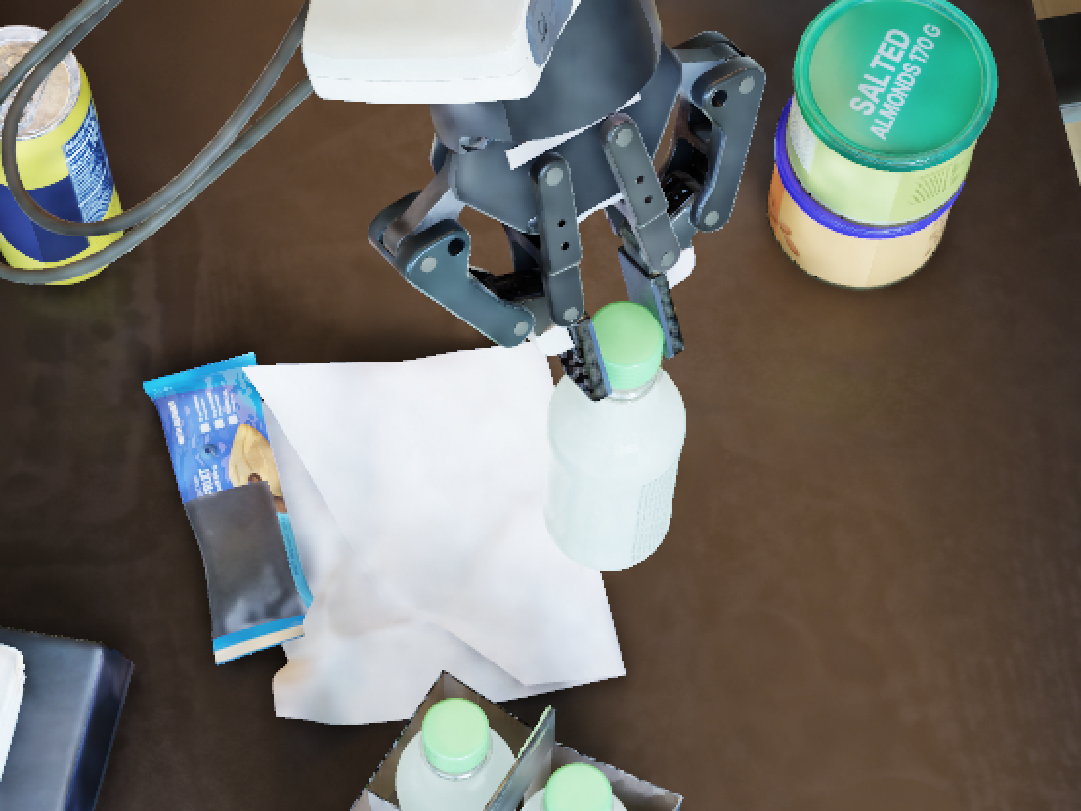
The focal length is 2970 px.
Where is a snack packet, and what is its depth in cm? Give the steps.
Pixel: (231, 462)
Edge pixels: (198, 367), (271, 646)
Size in pixels = √((271 − 198)² + (646 − 367)²) = 288 px
Physical size ≈ 13.5 cm
Depth = focal length × physical size / size in pixels = 2970 × 13.5 / 288 = 139.2 cm
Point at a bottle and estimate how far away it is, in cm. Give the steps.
Pixel: (620, 477)
Edge pixels: (547, 459), (678, 463)
Size in pixels = √((678 − 547)² + (463 − 459)²) = 131 px
Physical size ≈ 4.7 cm
Depth = focal length × physical size / size in pixels = 2970 × 4.7 / 131 = 106.6 cm
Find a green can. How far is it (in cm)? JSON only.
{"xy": [859, 200], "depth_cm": 129.9}
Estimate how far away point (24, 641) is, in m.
1.260
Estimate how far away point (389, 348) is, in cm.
135.8
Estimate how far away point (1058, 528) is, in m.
1.340
